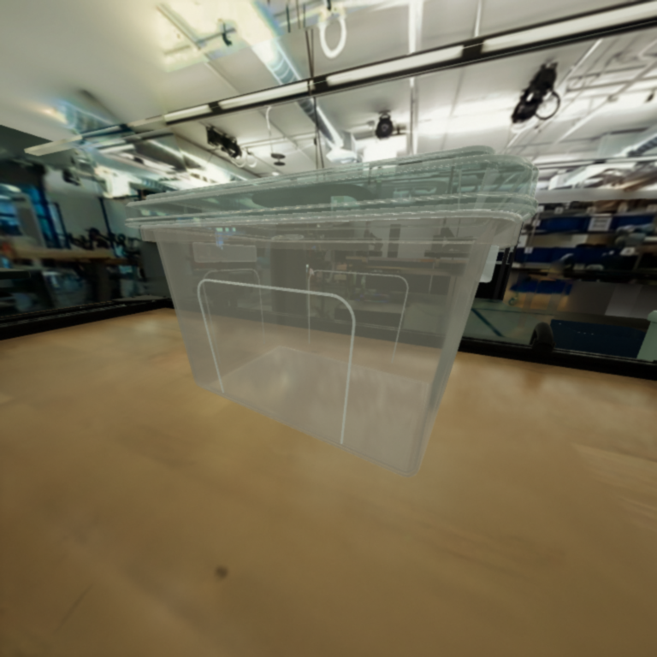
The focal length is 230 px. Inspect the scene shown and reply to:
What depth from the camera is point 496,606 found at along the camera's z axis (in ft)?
0.311

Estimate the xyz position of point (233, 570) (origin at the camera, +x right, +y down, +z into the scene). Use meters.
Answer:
(-0.042, 0.108, 0.103)

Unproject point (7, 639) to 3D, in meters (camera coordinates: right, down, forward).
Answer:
(-0.115, 0.112, 0.083)

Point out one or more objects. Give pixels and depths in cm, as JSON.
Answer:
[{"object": "clear plastic lid", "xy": [355, 188], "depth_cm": 9.2}]

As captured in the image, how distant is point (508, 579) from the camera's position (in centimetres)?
10.3

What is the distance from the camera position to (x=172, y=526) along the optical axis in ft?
0.389

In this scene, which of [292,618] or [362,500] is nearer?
[292,618]

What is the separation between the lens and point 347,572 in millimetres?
104

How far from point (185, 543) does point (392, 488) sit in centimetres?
11.2

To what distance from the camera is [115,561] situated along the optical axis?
10.5cm

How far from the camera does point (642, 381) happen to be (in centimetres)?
28.3

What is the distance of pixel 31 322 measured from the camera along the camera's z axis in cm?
36.2

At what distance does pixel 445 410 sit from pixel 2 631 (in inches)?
10.48

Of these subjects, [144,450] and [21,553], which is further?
[144,450]

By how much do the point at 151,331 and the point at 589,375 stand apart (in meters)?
0.644

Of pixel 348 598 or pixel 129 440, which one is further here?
pixel 129 440

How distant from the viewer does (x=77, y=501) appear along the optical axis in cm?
12.9

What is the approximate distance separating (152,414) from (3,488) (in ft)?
0.252
